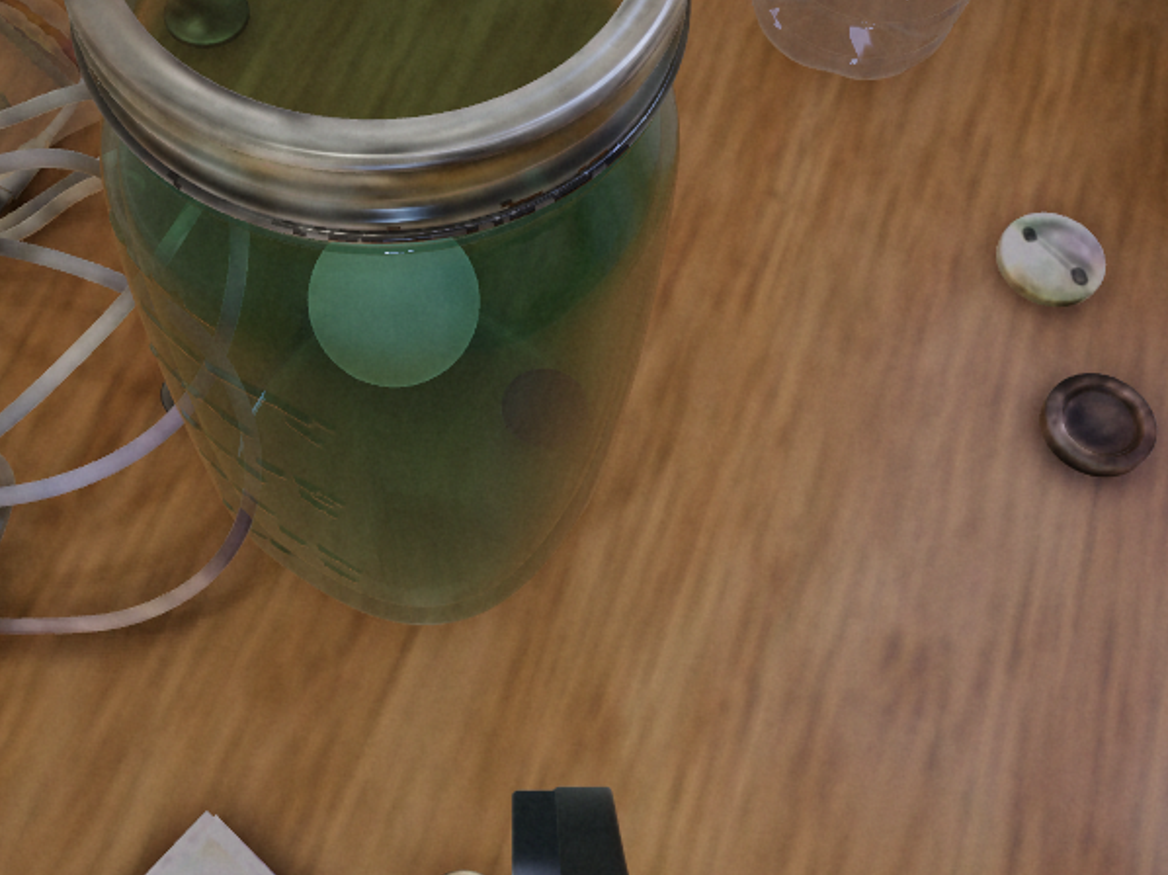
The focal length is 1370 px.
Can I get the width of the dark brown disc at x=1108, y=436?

The estimated width of the dark brown disc at x=1108, y=436 is 2.7 centimeters.

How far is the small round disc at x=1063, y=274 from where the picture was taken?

In camera coordinates, the small round disc at x=1063, y=274 has a depth of 35.7 centimeters.

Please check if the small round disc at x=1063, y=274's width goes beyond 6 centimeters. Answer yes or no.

No.

